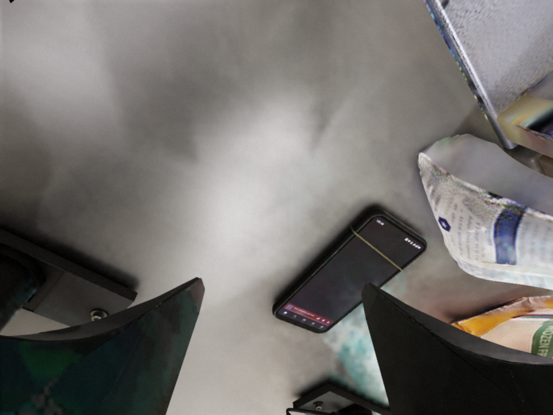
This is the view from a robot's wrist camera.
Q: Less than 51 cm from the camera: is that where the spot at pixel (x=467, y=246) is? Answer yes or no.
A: yes
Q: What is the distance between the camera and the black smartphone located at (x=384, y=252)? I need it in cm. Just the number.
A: 26.3
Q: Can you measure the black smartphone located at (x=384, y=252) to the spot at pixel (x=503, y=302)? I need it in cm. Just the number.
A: 21.2
